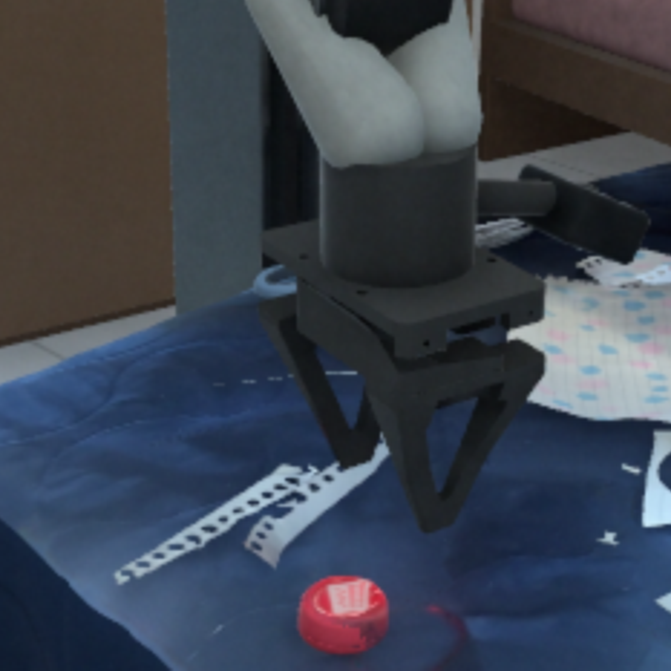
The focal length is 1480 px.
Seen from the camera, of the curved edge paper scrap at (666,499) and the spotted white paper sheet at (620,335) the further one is the spotted white paper sheet.
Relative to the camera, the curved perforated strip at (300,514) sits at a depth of 676 mm.
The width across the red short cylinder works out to 35 mm.
